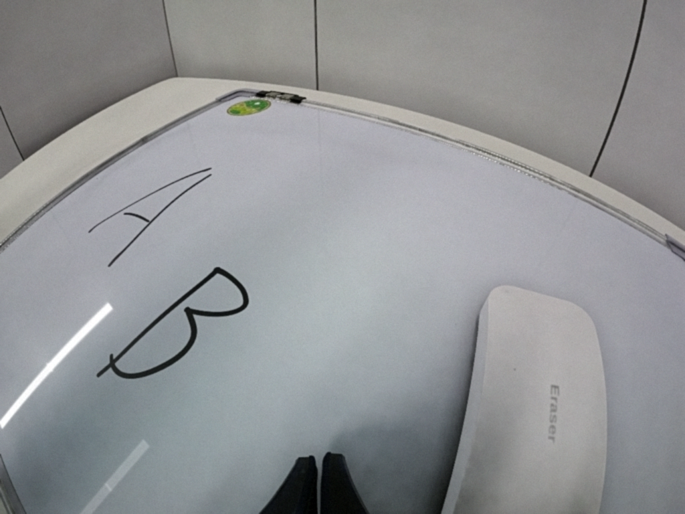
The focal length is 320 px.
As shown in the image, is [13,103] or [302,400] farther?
[13,103]

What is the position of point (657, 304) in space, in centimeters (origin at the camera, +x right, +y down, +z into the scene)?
(22.9, 3.4, 15.1)

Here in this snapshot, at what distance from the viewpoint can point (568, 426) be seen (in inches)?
3.31

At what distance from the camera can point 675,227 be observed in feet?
0.770

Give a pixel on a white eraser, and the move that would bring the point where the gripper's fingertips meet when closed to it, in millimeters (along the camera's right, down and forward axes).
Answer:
[558, 417], offset (84, -10, 4)

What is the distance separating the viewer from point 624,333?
139 millimetres

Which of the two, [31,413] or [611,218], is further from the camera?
[611,218]

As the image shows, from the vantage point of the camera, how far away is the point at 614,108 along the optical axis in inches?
9.48

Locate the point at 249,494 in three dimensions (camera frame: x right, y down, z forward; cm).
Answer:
(-3.6, 9.2, 9.7)

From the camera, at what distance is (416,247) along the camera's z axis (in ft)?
0.614

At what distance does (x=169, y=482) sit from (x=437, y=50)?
0.444 m

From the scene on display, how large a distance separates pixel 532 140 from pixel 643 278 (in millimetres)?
226

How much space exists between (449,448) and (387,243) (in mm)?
118

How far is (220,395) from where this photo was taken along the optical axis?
125 mm

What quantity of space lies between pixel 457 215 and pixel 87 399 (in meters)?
0.248

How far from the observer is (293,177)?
23.9cm

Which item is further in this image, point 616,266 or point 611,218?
point 611,218

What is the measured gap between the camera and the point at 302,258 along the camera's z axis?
0.595 feet
